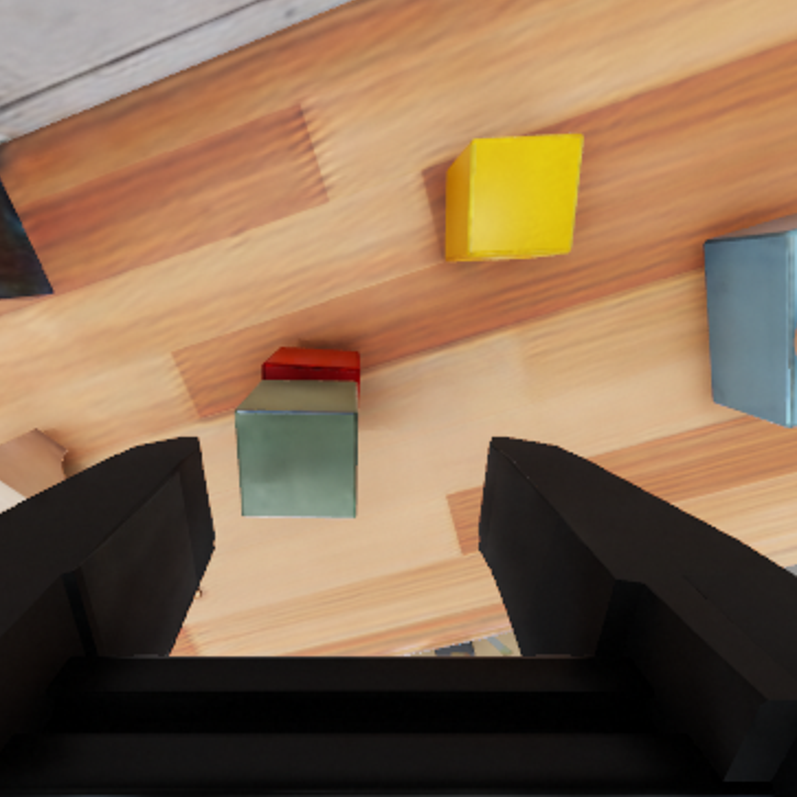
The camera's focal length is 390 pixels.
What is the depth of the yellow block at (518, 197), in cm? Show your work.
Real span ≈ 3.7 cm
Endpoints: (446, 197), (577, 197)
Apparent span = 577 - 446 = 131 px
Distance from the camera = focal length * real span / apparent span = 390 * 3.7 / 131 = 11.0 cm
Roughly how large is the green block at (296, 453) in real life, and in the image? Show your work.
Real span ≈ 3.8 cm
Endpoints: (296, 379), (296, 518)
Apparent span = 518 - 379 = 139 px
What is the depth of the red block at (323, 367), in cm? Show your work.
Real span ≈ 3.0 cm
Endpoints: (268, 358), (360, 374)
Apparent span = sqrt((360 - 268)^2 + (374 - 358)^2) = 93 px
Distance from the camera = focal length * real span / apparent span = 390 * 3.0 / 93 = 12.6 cm
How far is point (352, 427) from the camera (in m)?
0.092
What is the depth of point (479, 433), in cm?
15.5
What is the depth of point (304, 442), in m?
0.093
